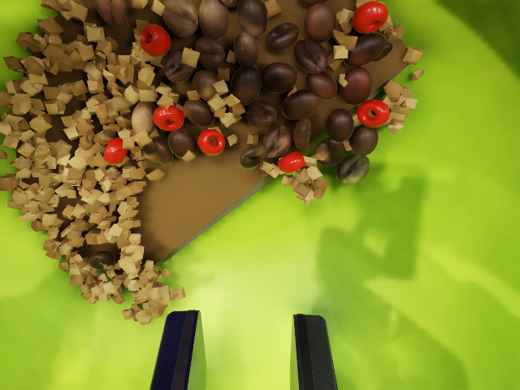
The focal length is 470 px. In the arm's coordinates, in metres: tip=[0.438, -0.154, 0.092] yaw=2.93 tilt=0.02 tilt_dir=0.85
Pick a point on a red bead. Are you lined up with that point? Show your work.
Red bead: pixel (294, 163)
Going straight down, the gripper lands at: (252, 194)
Offset right in the image ~ 0.012 m
Offset up in the image ~ 0.024 m
Image right, in the arm's axes = (cos(yaw), sin(yaw)) = (cos(2.93), sin(2.93)) = (-0.978, 0.210)
Image up, in the arm's axes = (-sin(yaw), cos(yaw)) = (-0.210, -0.978)
Move = offset right * image right + offset up * image up = 0.012 * (-0.978, 0.210) + 0.024 * (-0.210, -0.978) = (-0.017, -0.021) m
Goal = tip + move = (0.438, -0.154) + (-0.017, -0.021) = (0.421, -0.175) m
Distance to move = sqrt((-0.017)**2 + (-0.021)**2) = 0.027 m
Lined up (within 0.02 m)? 0.027 >= 0.02, so no
